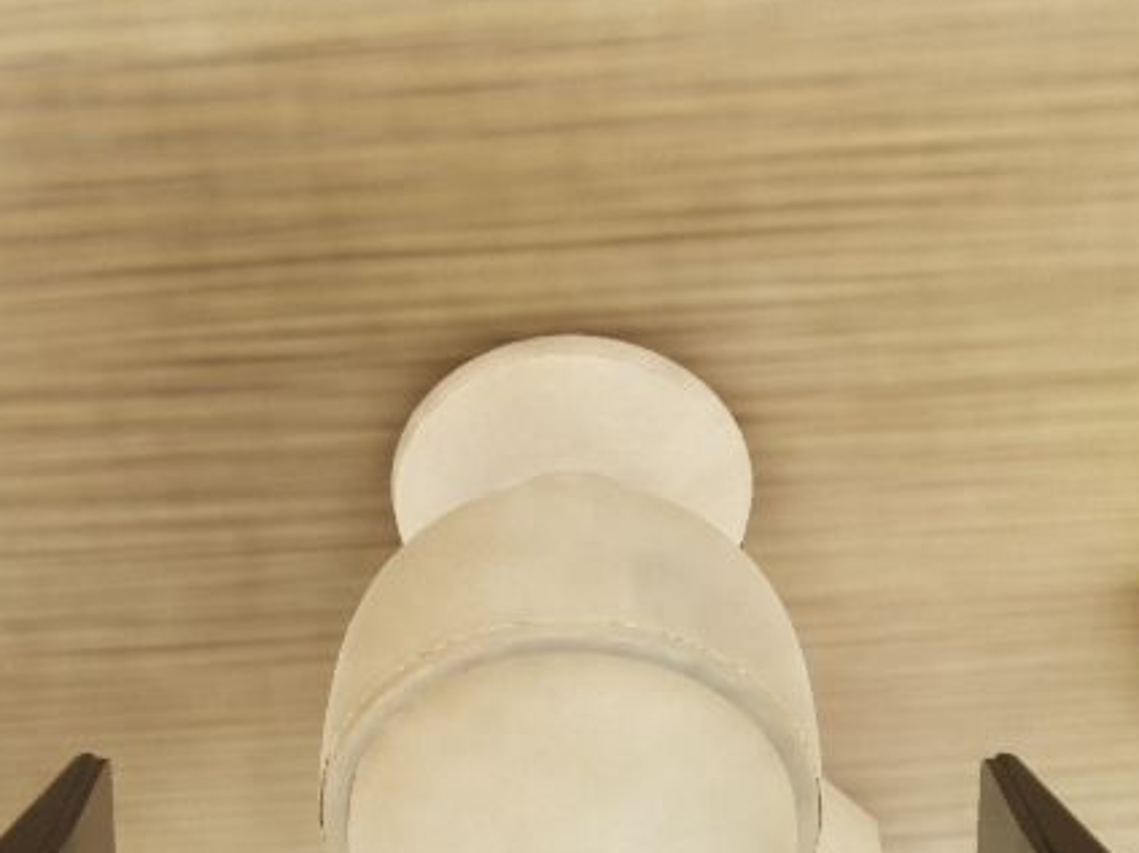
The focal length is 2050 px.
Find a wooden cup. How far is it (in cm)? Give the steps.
Location: (652, 566)
Edge pixels: (350, 622), (790, 622)
Apparent size = 790 - 350 = 440 px
Physical size ≈ 4.2 cm
Distance from the camera = focal length × physical size / apparent size = 2050 × 4.2 / 440 = 19.6 cm
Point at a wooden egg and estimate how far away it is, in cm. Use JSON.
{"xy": [502, 819], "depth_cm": 17.2}
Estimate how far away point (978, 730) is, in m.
0.26
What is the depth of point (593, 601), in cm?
18.3
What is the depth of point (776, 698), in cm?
18.5
